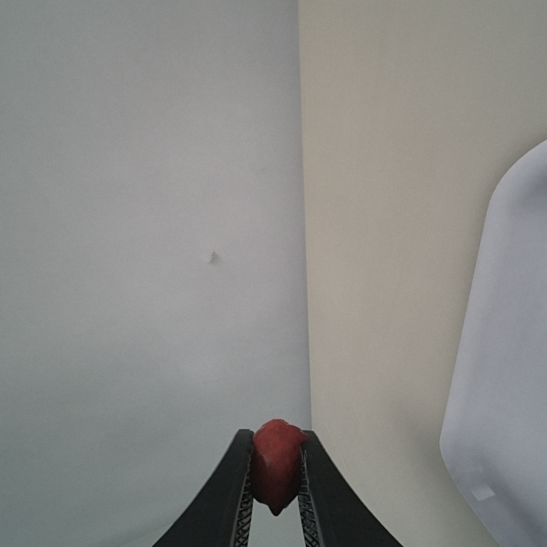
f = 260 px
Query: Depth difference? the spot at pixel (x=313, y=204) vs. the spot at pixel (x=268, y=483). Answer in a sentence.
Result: That's about 7.9 inches.
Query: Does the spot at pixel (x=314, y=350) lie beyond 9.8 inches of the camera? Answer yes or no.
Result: yes
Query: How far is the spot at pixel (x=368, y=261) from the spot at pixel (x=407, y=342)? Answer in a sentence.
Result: The distance is about 2.6 inches.
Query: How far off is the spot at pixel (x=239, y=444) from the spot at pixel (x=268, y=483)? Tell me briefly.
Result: Close to 0.5 inches.
